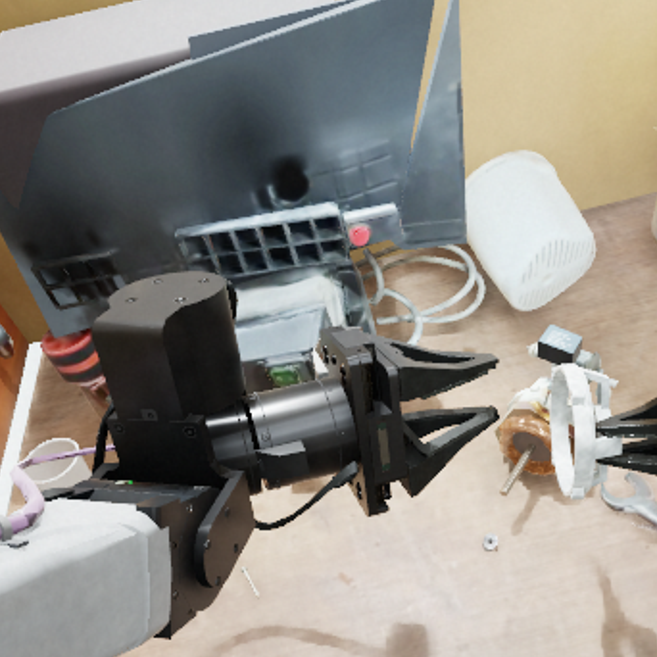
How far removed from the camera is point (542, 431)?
574mm

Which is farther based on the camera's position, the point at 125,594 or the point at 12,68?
the point at 12,68

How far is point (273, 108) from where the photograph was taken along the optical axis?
57.2cm

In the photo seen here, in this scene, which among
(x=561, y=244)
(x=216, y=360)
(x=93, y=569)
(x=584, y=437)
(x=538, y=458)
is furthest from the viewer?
(x=561, y=244)

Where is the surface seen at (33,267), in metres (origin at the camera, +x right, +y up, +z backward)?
(-0.278, 0.052, -0.632)

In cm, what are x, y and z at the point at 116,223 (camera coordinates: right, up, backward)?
(-19.4, 9.1, -61.9)

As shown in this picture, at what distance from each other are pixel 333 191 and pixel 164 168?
15.0 cm

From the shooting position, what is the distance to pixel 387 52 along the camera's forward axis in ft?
1.822

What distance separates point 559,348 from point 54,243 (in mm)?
490

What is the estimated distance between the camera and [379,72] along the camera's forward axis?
56.2cm

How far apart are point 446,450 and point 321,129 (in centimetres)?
32.8

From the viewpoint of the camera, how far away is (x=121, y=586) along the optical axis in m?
0.226

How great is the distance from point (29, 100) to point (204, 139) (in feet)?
0.455

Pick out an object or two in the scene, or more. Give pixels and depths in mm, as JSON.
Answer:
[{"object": "dark grey panel", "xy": [120, 150], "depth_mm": 585}, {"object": "white spoked wheel", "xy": [586, 437], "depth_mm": 372}]

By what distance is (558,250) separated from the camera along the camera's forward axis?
75.7 cm

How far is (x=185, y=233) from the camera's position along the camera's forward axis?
2.014 ft

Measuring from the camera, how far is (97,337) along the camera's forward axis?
11.51 inches

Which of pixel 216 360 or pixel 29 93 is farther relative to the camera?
pixel 29 93
